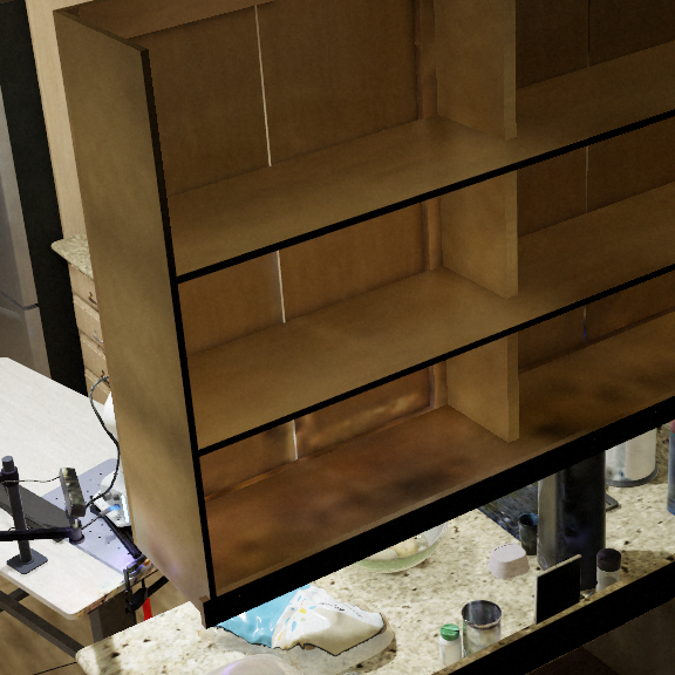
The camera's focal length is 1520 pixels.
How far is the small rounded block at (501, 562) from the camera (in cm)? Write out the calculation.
True size ~ 9.6 cm
Edges: (487, 568), (525, 555)
Size in pixels = sqrt((525 - 487)**2 + (568 - 555)**2) = 40 px
Distance = focal length * true size / size in pixels = 1520 * 9.6 / 40 = 364.8 cm
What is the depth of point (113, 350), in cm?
268.5
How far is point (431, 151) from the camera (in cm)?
272.5
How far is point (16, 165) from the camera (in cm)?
529.1
